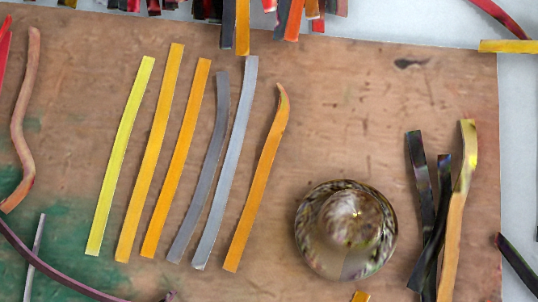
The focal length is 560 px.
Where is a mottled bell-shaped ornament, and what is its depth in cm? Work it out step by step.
Pixel: (358, 227)
Edges: (298, 207), (392, 254)
Apparent size = sqrt((392 - 298)^2 + (254 - 207)^2) = 105 px
True size: about 6.2 cm
Distance from the camera = focal length * true size / apparent size = 560 * 6.2 / 105 = 33.1 cm
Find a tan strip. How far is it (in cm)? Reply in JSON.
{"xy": [465, 178], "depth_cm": 34.6}
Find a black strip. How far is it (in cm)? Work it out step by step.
Pixel: (422, 273)
Edges: (418, 293), (450, 158)
Apparent size = sqrt((450 - 418)^2 + (293 - 158)^2) = 139 px
True size: about 8.7 cm
Distance from the camera = focal length * true size / apparent size = 560 * 8.7 / 139 = 35.1 cm
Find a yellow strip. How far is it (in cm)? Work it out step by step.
Pixel: (98, 232)
Edges: (90, 255), (147, 56)
Apparent size = sqrt((147 - 90)^2 + (255 - 56)^2) = 207 px
True size: about 13.9 cm
Distance from the camera = focal length * true size / apparent size = 560 * 13.9 / 207 = 37.6 cm
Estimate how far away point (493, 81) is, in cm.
37.6
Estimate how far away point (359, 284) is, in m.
0.343
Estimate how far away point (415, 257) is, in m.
0.347
